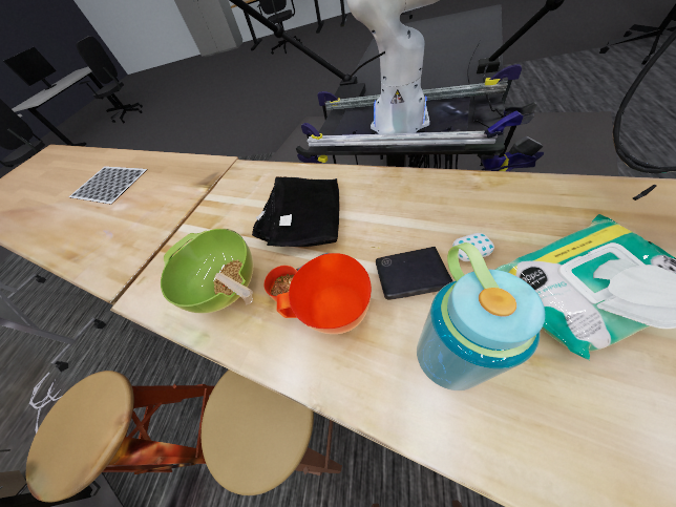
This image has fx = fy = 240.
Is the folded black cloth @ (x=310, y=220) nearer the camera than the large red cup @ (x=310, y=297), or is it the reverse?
The large red cup is in front.
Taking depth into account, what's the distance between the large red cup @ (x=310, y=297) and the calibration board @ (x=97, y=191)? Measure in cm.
It's about 106.3 centimeters.
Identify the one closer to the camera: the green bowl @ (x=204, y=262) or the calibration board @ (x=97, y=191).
That's the green bowl.
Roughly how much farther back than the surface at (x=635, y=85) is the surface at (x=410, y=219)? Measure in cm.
by 25.7 centimeters
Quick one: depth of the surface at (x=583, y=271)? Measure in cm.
Close to 38.5 centimeters.
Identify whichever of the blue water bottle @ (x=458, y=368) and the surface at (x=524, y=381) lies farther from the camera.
The surface at (x=524, y=381).
